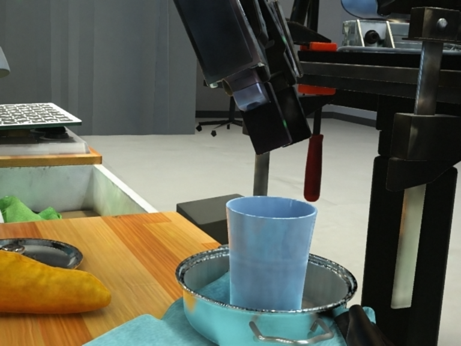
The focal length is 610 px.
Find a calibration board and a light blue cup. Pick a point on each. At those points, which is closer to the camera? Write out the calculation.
Calibration board: pixel (14, 113), depth ≈ 99.8 cm
Light blue cup: pixel (260, 268), depth ≈ 31.3 cm
Depths: 31.3 < 99.8
Closer: light blue cup
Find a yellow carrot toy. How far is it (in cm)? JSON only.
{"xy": [30, 286], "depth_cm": 35.1}
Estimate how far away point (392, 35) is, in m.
0.756
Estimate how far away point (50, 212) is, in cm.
80.9
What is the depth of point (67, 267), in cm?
42.7
